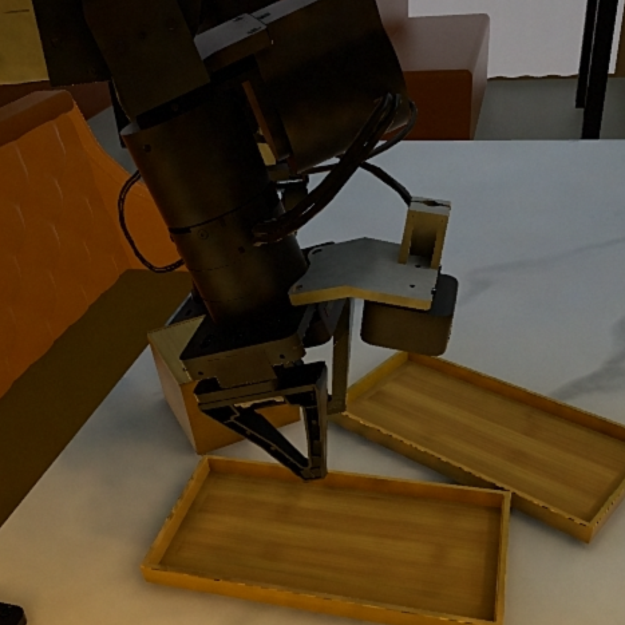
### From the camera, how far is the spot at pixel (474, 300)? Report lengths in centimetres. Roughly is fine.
Approx. 96 cm

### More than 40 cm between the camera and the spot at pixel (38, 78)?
No

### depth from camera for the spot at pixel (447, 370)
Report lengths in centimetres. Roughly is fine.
Approx. 80 cm

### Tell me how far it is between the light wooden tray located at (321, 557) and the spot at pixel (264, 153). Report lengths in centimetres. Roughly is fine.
Approx. 32 cm

